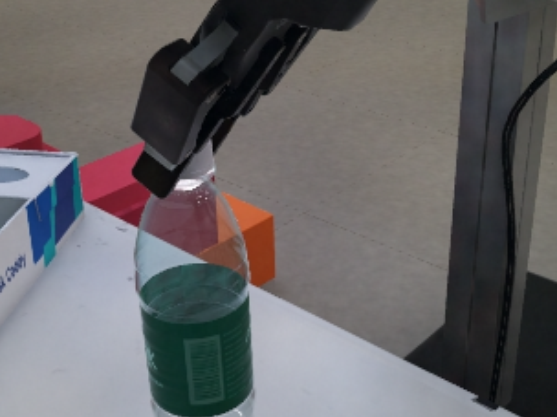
please estimate depth for point (458, 333)
(1) 0.31 m (2) 0.77 m (3) 0.49 m (4) 1.22 m
(4)
Tell me if the water bottle near (174, 300) is farther away than point (136, 395).
(1) Yes (2) No
(2)
distance camera point (504, 355)
(1) 1.23 m (2) 0.80 m
(1)
Could you estimate how far point (361, 192) is from the camera?
(1) 3.21 m (2) 2.14 m
(2)
Let me know the depth of point (301, 196).
(1) 4.08 m (2) 2.13 m
(2)
